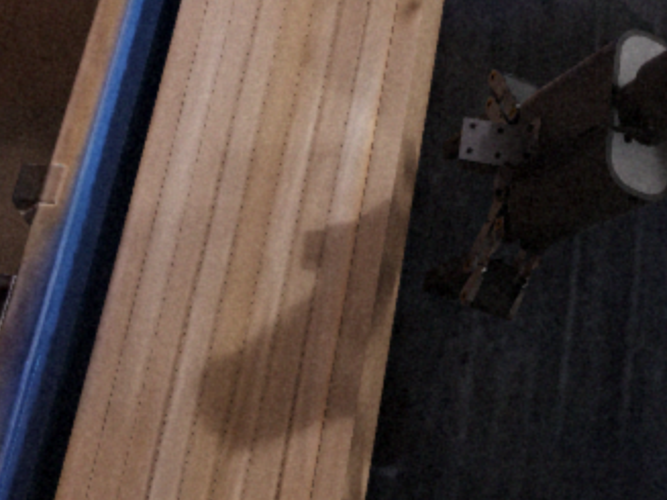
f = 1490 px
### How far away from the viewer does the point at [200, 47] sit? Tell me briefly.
Close to 1020 millimetres.

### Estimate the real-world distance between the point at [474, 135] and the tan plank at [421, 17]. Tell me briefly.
Estimated: 164 millimetres.

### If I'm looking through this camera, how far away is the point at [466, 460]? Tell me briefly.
The depth is 926 millimetres.

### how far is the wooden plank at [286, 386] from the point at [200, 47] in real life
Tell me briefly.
About 261 millimetres, straight-line.

